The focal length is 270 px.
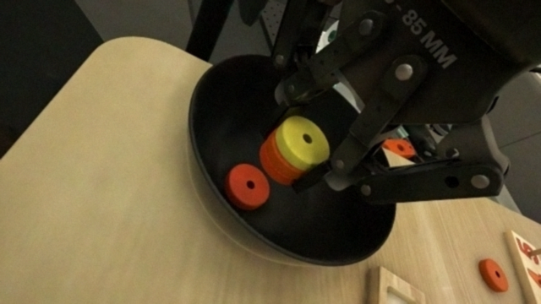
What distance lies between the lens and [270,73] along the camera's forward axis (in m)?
0.243

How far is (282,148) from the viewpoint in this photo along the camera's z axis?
0.165 metres

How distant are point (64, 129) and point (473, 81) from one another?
227mm

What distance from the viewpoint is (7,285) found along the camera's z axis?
0.132m

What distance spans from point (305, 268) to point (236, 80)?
0.161 metres

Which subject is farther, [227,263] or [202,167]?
[227,263]

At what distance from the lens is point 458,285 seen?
0.299 meters

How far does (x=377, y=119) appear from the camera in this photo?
0.404ft

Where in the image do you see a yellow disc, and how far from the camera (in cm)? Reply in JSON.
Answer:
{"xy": [292, 140], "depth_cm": 16.4}

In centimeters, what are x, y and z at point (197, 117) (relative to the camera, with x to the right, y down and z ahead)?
(-5.2, -2.5, 19.7)

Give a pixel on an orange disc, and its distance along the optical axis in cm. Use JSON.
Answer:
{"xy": [501, 285], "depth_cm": 32.0}

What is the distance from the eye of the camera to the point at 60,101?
0.627 ft

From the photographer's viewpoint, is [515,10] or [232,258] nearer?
[515,10]

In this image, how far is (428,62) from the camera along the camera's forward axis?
0.108 metres

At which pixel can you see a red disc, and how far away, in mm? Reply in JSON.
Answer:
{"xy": [240, 188], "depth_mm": 207}

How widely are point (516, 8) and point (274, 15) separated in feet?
2.015

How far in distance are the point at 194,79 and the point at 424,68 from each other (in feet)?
0.694

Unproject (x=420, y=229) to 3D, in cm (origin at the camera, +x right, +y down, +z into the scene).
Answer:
(17.4, 9.0, 31.9)

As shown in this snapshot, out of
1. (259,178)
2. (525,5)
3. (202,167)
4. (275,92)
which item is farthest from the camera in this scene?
(259,178)

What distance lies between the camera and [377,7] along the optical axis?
0.118 meters
